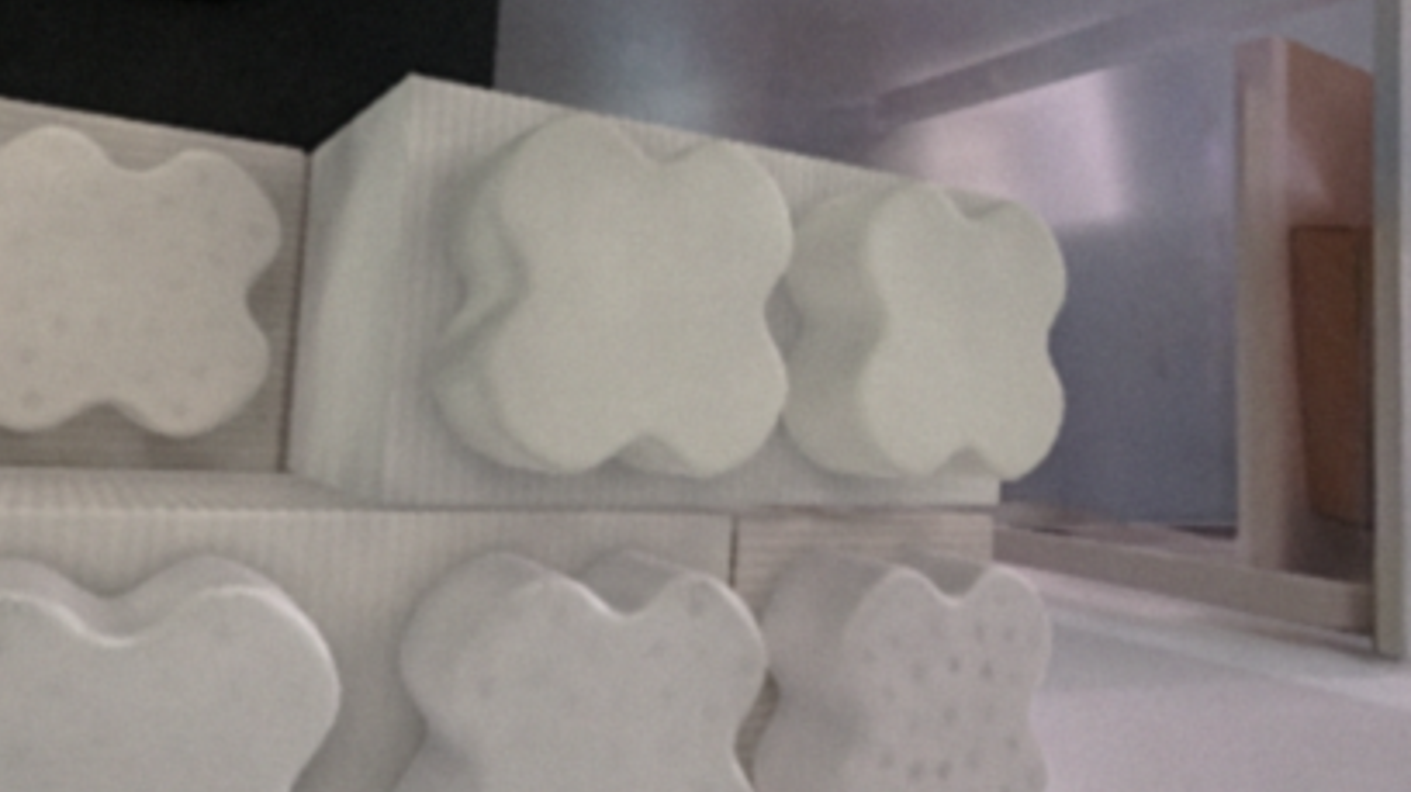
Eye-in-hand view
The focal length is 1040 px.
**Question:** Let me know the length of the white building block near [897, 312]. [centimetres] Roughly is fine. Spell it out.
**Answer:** thirty-two centimetres

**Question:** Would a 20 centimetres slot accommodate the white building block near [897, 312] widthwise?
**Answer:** yes

